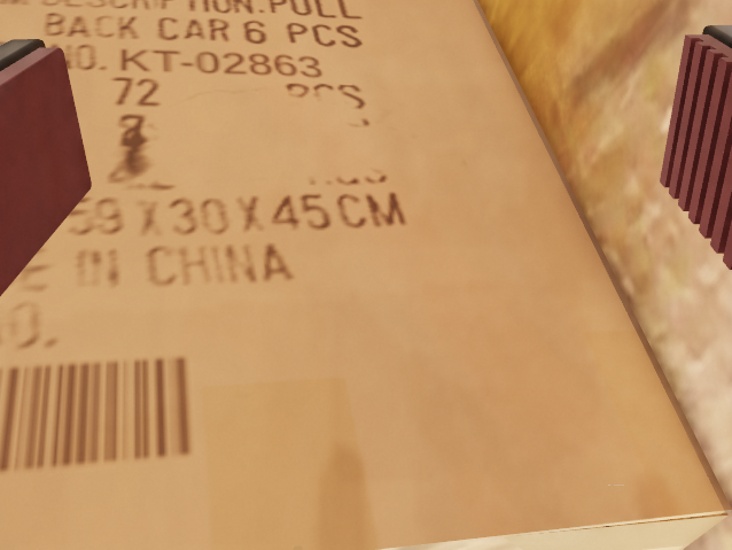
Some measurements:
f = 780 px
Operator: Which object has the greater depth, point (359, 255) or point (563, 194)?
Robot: point (563, 194)
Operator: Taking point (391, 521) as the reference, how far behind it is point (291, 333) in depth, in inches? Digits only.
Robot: 1.5
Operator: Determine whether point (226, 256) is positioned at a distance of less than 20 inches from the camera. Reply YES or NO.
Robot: YES
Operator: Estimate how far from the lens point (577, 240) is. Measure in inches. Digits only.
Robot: 13.2
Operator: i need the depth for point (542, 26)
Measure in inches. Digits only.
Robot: 15.2
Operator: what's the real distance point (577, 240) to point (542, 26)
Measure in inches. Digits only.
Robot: 4.7
